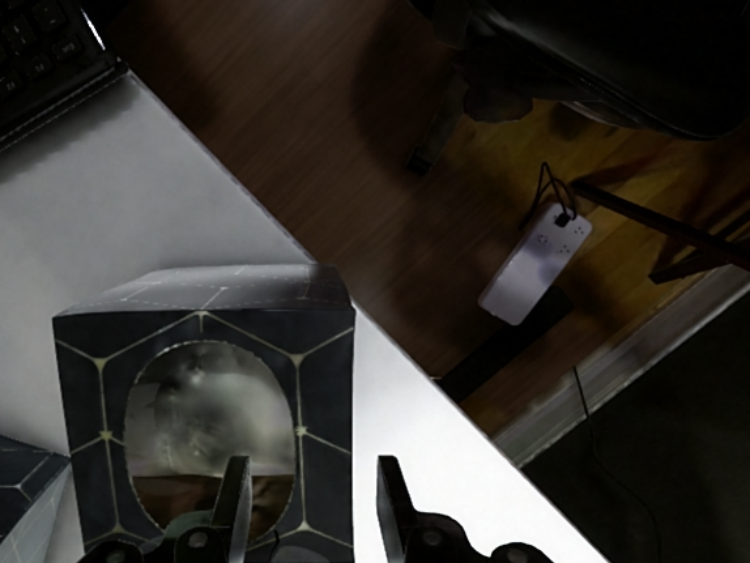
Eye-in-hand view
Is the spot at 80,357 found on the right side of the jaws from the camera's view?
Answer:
no
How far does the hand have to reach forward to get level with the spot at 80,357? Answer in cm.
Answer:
2.4 centimetres
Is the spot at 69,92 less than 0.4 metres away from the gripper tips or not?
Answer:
yes
